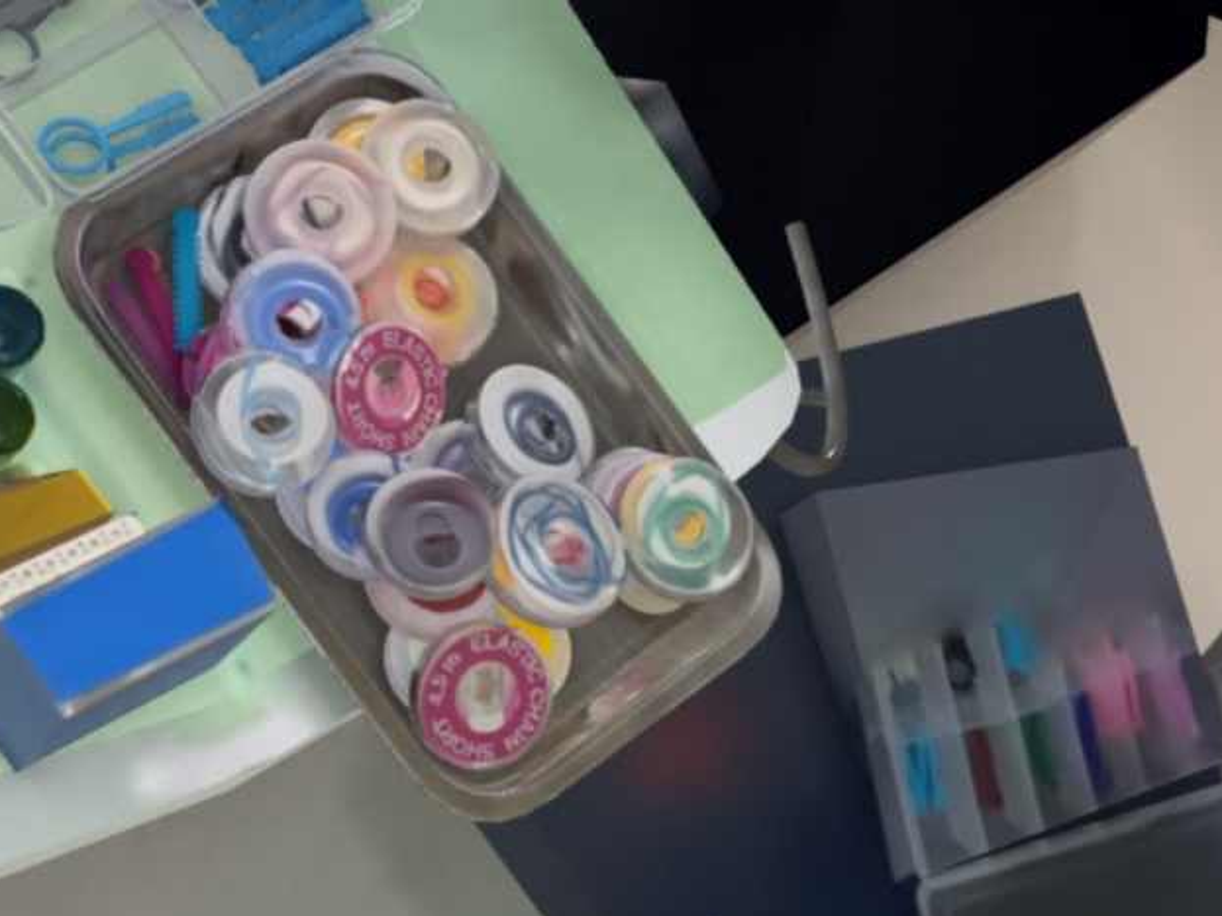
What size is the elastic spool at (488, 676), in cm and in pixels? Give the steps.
True span: about 5.6 cm
Endpoints: (447, 760), (513, 627)
Apparent span = sqrt((513 - 447)^2 + (760 - 627)^2) = 148 px
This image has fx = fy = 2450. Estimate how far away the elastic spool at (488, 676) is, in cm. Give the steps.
Distance = focal length * true span / apparent span = 2450 * 5.6 / 148 = 92.7 cm
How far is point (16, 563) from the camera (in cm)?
89.2
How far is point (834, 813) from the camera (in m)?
1.544
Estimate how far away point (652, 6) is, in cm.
181.2
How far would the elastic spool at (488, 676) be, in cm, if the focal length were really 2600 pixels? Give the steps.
Distance = focal length * true span / apparent span = 2600 * 5.6 / 148 = 98.4 cm
